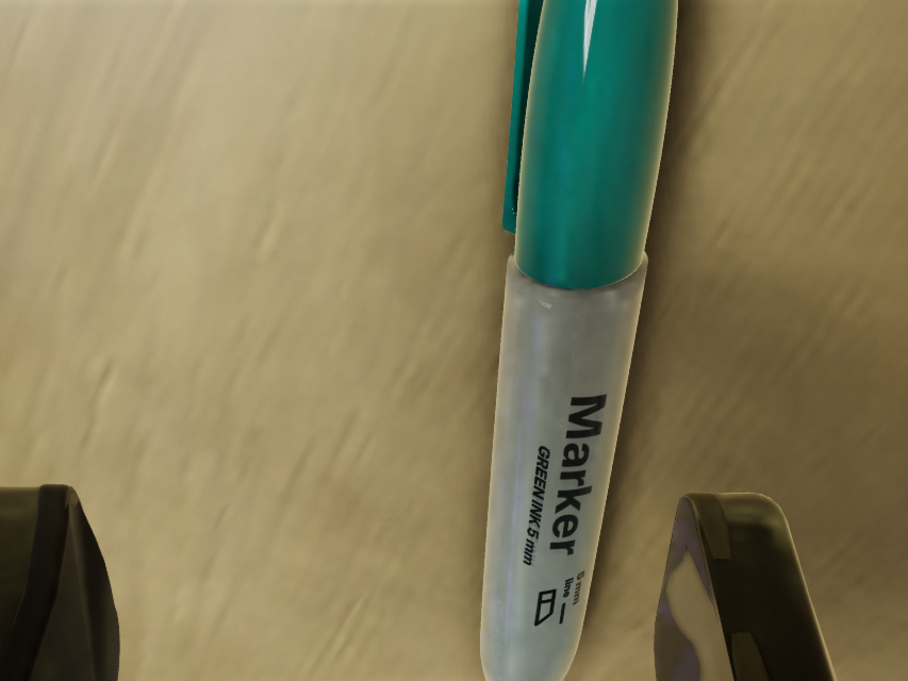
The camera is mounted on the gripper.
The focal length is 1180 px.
Is the spot at (x=229, y=271) right of the gripper or left of it?
Answer:
left
Forward distance along the approach axis, fingertips to the spot at (x=229, y=271) (meters)?
Answer:
~0.082 m
I want to know the distance between the gripper fingertips and the spot at (x=231, y=650). I need it in meters.
Answer:
~0.137 m
Does the TCP fall short of the spot at (x=237, y=206) after 0.2 m along its heading? True or false?
Answer:
false
For alignment with the spot at (x=237, y=206), is a rightward move of the end effector required? True or false?
Answer:
false
